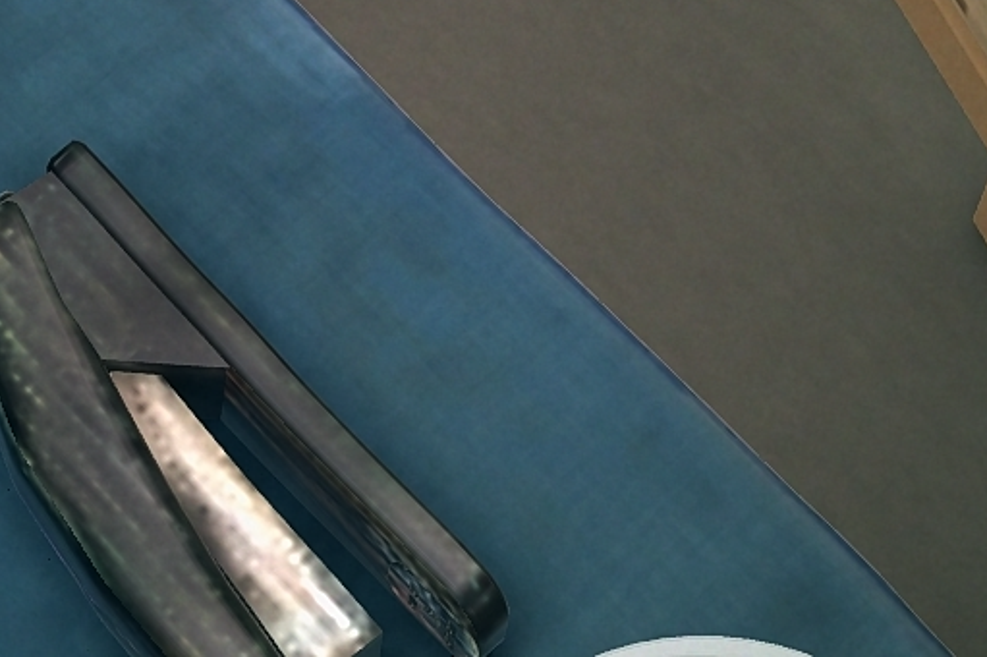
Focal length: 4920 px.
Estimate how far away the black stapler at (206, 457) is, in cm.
89.3
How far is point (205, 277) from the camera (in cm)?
90.1
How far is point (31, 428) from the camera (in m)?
0.889
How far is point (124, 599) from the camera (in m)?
0.878
